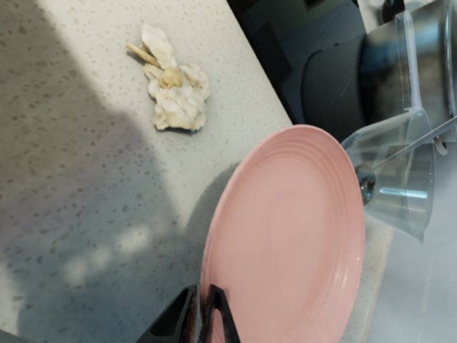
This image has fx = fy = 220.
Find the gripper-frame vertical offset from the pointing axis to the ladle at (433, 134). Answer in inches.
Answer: up: 4.7 inches
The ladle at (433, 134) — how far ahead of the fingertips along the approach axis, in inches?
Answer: 7.7 inches
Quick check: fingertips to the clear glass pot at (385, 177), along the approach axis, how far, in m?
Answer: 0.133 meters
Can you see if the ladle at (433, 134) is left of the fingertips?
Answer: nope
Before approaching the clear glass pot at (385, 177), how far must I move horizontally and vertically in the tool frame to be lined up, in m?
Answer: right: 0.196 meters; up: 0.058 meters
